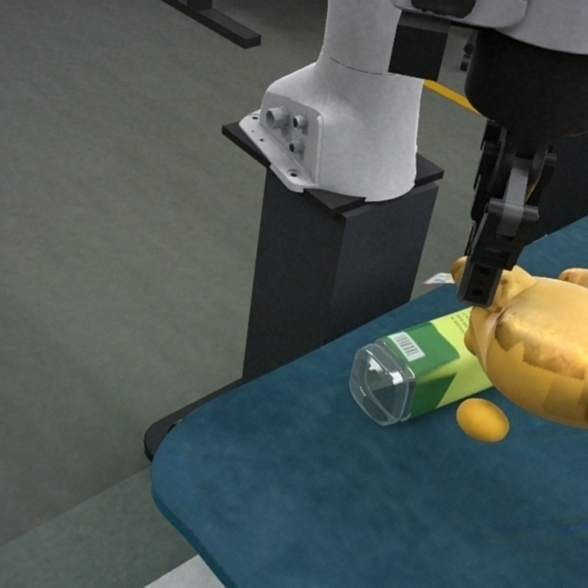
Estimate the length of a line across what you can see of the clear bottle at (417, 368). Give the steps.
True span: about 6.8 cm
Edge pixels: (404, 329), (431, 409)
Apparent span = sqrt((431 - 404)^2 + (409 - 329)^2) = 84 px
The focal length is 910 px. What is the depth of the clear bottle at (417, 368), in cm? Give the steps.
Depth = focal length * true span / apparent span = 910 * 6.8 / 84 = 73.7 cm
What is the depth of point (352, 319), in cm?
108.1
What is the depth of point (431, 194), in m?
1.033
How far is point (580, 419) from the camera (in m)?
0.527
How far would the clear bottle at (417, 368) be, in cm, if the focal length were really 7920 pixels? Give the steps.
Depth = focal length * true span / apparent span = 7920 * 6.8 / 84 = 641.1 cm
